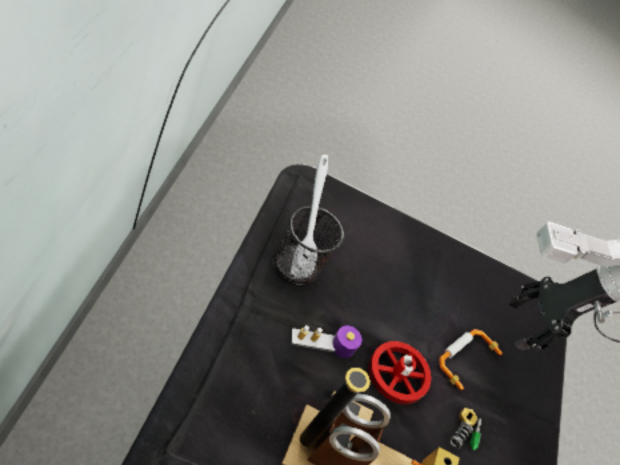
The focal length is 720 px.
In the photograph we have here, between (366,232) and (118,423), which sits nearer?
(366,232)

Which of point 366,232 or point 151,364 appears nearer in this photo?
point 366,232

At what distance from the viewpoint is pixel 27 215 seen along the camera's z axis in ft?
3.500

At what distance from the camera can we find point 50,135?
1002mm

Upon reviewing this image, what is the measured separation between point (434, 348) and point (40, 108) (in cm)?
69.3

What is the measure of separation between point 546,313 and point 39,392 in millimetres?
1191

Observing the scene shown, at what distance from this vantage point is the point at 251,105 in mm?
2498

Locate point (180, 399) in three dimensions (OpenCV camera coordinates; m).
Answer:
(-0.174, 0.225, 0.972)

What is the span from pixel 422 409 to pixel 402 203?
1.425 meters

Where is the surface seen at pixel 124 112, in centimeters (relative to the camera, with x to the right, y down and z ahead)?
(-33.8, -21.9, 131.8)

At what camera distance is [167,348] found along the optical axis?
1836 mm

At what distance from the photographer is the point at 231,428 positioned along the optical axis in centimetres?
97.1

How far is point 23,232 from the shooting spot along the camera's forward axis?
3.563 ft

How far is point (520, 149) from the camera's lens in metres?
2.886

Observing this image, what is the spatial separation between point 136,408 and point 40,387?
0.731 ft

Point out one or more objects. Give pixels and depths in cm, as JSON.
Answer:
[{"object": "black mesh pen holder", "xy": [283, 263], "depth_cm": 115.8}, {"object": "purple cylinder", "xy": [347, 337], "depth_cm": 108.2}, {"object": "pipe", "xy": [462, 343], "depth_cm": 117.5}, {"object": "flywheel", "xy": [398, 369], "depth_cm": 108.7}, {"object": "white utensil", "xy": [322, 172], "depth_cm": 109.8}]

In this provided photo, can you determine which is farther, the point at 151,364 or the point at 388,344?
the point at 151,364

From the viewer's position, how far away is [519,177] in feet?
9.087
